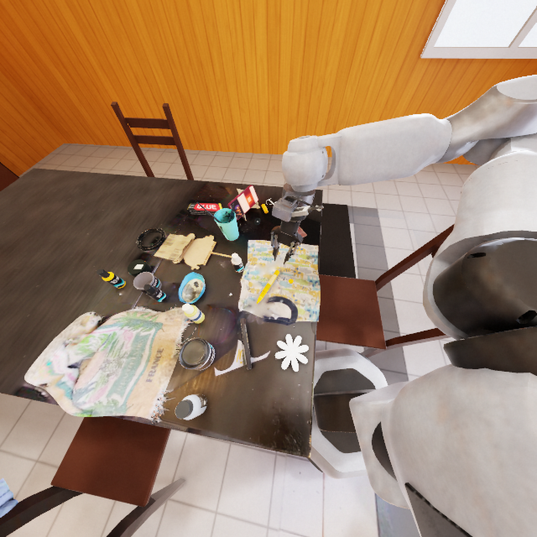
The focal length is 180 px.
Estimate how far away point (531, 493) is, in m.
0.120
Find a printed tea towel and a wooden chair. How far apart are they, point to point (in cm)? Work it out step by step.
Printed tea towel: at (111, 366), depth ≈ 51.6 cm
Wooden chair: at (341, 306), depth ≈ 96.4 cm
Offset across the image ≈ 82.4 cm
Depth offset = 96.4 − 51.6 = 44.8 cm
Distance = √(offset across the image² + depth offset²) = √(82.4² + 44.8²) = 93.8 cm
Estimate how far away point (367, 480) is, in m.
0.953
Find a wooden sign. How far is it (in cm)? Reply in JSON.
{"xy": [190, 257], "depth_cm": 70.3}
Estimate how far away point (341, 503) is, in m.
0.915
